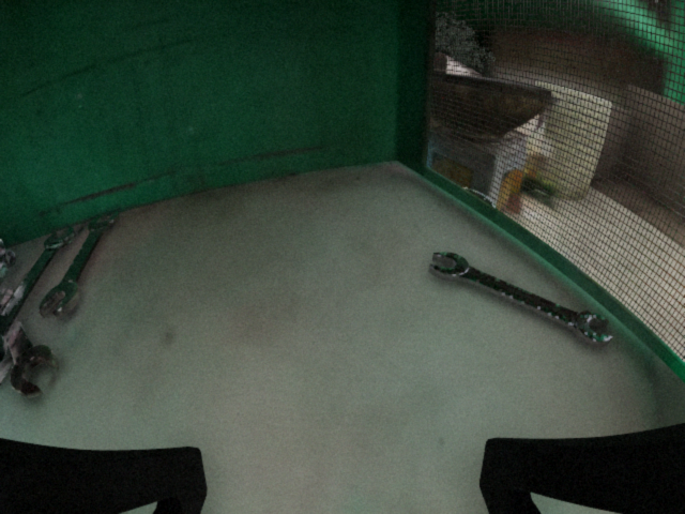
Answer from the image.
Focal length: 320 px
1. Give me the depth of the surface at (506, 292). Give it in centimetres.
15.9
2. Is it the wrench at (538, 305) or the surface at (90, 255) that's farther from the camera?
surface at (90, 255)
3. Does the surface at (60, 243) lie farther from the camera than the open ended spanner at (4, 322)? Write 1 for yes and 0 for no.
1
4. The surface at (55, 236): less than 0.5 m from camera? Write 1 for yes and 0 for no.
1
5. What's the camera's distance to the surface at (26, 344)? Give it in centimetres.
12.1
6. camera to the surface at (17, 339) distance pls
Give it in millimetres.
123
